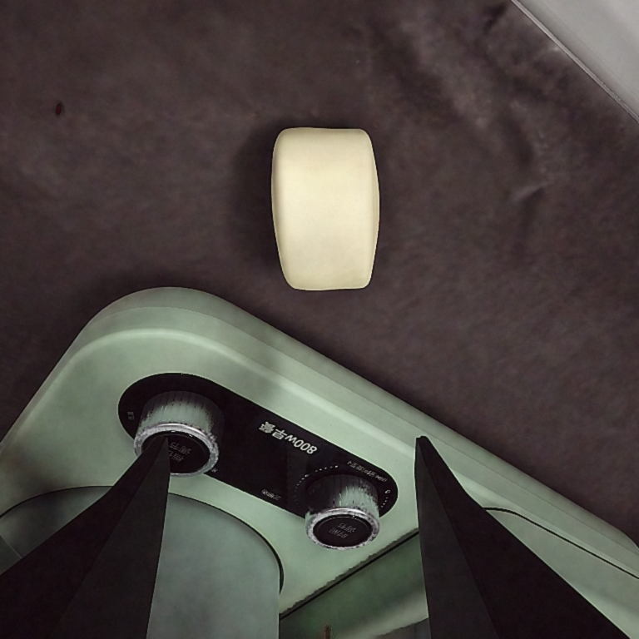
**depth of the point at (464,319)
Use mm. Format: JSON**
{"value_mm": 294}

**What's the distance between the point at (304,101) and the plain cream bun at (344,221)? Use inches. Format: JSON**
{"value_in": 2.1}

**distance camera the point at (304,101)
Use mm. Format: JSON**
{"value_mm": 228}

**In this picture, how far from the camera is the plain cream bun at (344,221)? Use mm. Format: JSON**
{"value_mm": 211}

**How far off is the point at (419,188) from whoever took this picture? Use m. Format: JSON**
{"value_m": 0.251}

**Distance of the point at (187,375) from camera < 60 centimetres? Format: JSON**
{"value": true}

